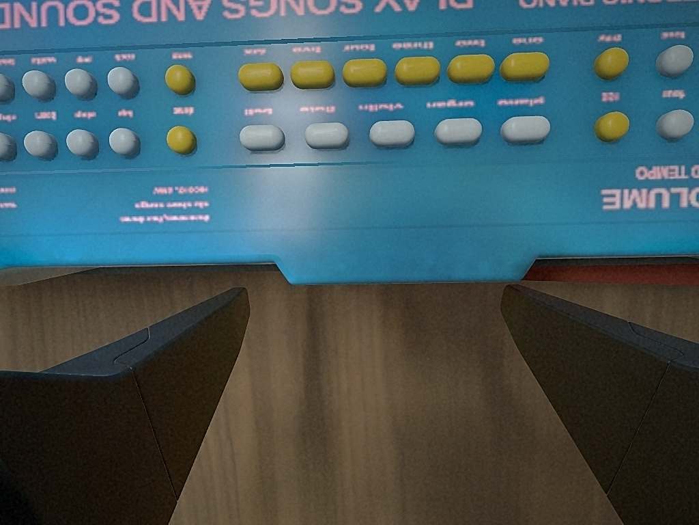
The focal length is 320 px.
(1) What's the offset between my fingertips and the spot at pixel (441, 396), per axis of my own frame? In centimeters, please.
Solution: right 4.1 centimetres, then down 7.8 centimetres, then forward 3.4 centimetres
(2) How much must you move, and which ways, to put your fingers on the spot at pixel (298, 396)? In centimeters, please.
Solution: left 3.6 centimetres, then down 8.0 centimetres, then forward 3.7 centimetres
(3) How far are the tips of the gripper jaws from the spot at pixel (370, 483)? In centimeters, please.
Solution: 12.9 centimetres
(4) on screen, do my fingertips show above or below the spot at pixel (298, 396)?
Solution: above
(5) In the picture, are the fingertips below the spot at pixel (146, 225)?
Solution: yes
